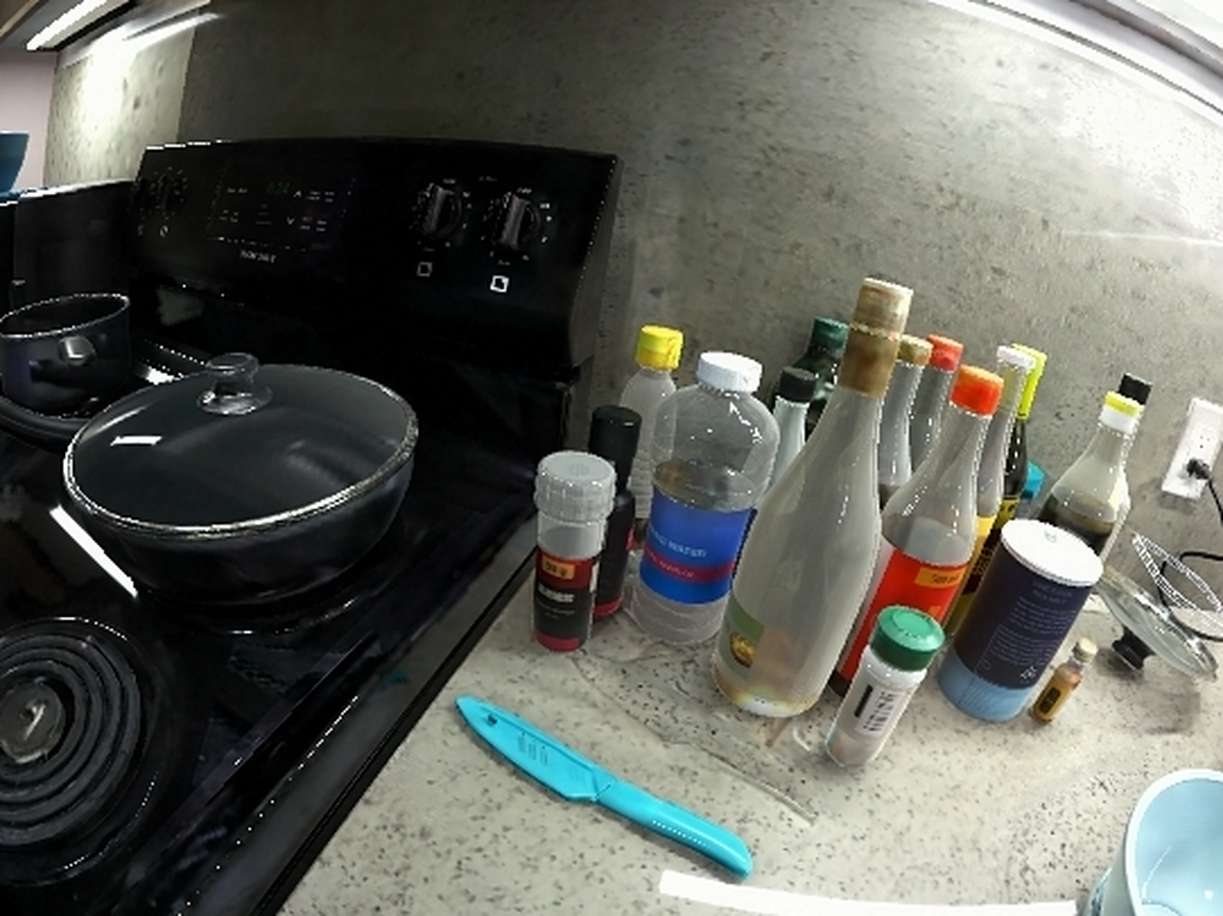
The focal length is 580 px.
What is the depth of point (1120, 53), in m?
0.387
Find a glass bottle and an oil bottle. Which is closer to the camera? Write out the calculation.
Glass bottle: pixel (783, 559), depth ≈ 32.1 cm
Oil bottle: pixel (1063, 507), depth ≈ 39.2 cm
Comparison: 32.1 < 39.2
Closer to the camera: glass bottle
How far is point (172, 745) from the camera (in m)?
0.165
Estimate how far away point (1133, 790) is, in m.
0.285
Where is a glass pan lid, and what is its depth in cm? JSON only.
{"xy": [233, 433], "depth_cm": 26.9}
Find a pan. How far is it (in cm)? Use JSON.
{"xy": [238, 568], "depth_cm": 22.8}
